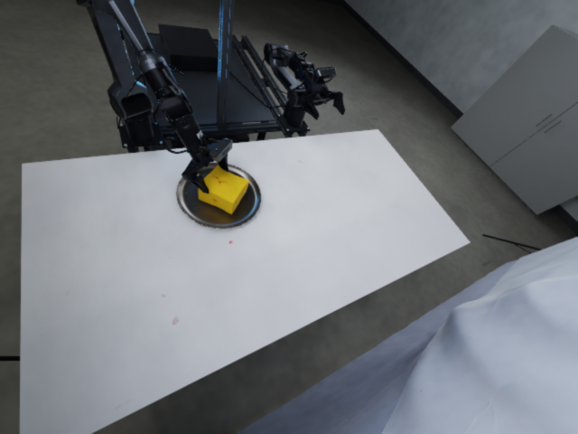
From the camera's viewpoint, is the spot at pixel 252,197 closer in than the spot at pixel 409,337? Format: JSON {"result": true}
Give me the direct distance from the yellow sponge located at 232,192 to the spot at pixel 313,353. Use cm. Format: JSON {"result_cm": 105.9}
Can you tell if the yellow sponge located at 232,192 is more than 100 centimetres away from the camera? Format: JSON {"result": false}
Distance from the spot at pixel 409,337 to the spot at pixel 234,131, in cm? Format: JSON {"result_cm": 128.7}
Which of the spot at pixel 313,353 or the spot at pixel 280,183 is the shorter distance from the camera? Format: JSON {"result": "spot at pixel 280,183"}
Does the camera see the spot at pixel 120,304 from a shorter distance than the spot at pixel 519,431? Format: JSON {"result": false}
